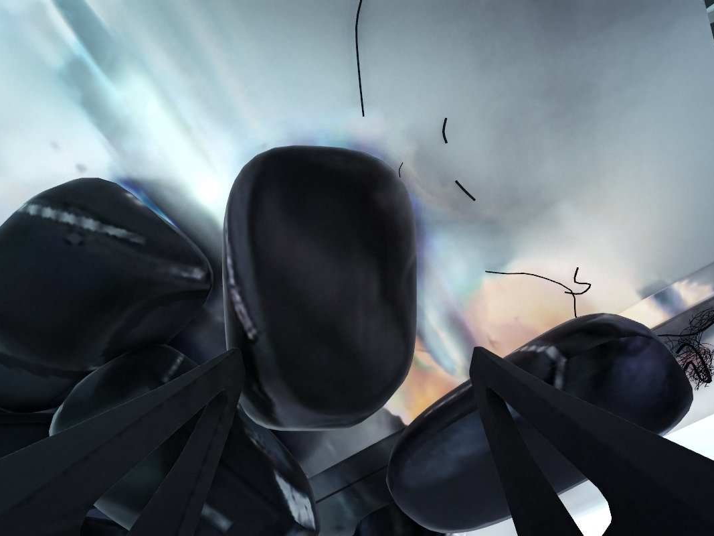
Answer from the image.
Note to self: check how much farther the black thread scrap at pixel x=682, y=346 is from the camera than the point at x=215, y=498.

around 3.2 cm

Which is further off, the point at x=187, y=494 or the point at x=599, y=353?

the point at x=599, y=353

Let me know the depth of the black case at pixel x=315, y=370.

around 11.5 cm

Report the depth value at the point at x=578, y=394.

around 11.5 cm

Measure the straight-line distance from the black thread scrap at pixel x=682, y=346 to the point at x=40, y=417.

around 32.1 cm

What depth would a depth sensor at the camera report for the point at x=40, y=417?

around 13.3 cm

